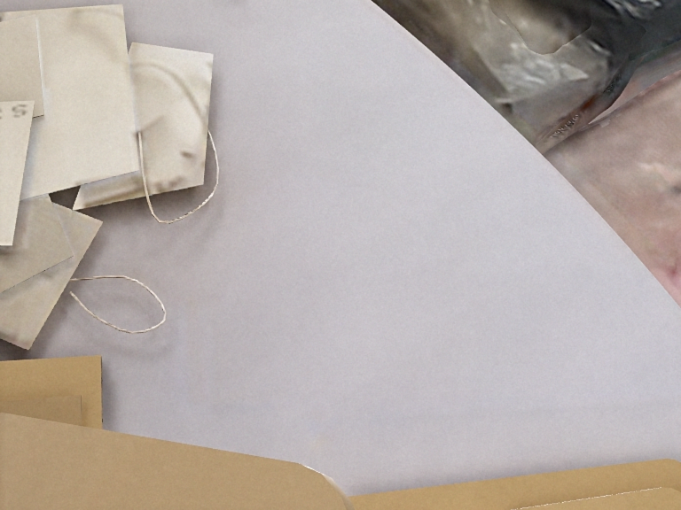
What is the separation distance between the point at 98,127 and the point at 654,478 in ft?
0.893

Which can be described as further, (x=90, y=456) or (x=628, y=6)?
(x=628, y=6)

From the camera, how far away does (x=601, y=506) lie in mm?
297

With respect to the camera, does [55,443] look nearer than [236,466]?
No

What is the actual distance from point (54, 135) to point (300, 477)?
0.832 ft

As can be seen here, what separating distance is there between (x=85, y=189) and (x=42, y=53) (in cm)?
6.5

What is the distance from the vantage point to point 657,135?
0.569 meters

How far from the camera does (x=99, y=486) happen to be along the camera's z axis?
0.349 feet

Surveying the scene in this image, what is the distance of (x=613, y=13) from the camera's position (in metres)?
0.520

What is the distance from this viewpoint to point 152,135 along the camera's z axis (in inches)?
12.29

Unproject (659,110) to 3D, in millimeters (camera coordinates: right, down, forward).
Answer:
(248, -113, 577)

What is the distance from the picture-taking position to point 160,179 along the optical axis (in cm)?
30.6

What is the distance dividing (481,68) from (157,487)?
0.444 m

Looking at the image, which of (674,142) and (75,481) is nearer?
(75,481)

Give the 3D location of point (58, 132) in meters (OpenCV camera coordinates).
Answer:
(-0.115, -0.050, 0.301)

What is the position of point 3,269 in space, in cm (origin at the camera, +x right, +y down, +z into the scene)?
(-12.7, 0.5, 27.9)

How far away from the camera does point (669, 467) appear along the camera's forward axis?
311mm

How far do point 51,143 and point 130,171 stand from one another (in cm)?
3.3

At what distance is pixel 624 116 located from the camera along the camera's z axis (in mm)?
562

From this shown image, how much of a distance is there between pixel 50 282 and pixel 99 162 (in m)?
0.053

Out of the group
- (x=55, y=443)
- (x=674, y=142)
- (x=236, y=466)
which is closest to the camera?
(x=236, y=466)

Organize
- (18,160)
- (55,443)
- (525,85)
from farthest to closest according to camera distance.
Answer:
(525,85)
(18,160)
(55,443)

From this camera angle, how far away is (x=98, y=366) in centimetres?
27.4
